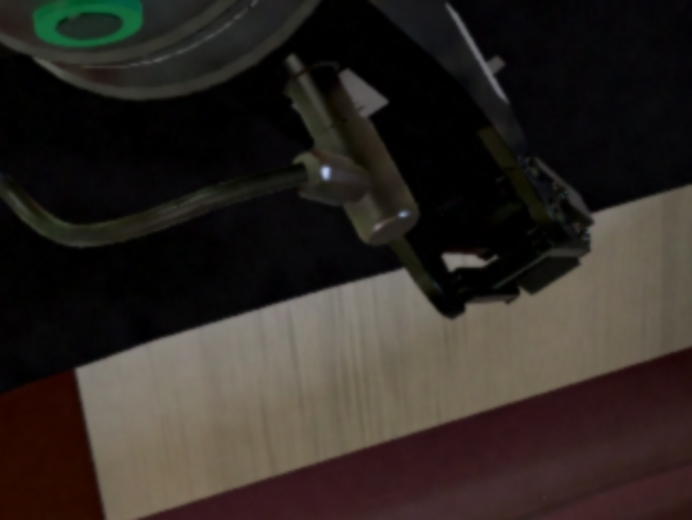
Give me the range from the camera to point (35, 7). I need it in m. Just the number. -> 0.292
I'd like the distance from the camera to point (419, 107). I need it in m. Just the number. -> 0.374
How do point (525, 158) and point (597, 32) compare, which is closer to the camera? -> point (525, 158)
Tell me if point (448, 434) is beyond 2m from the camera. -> no
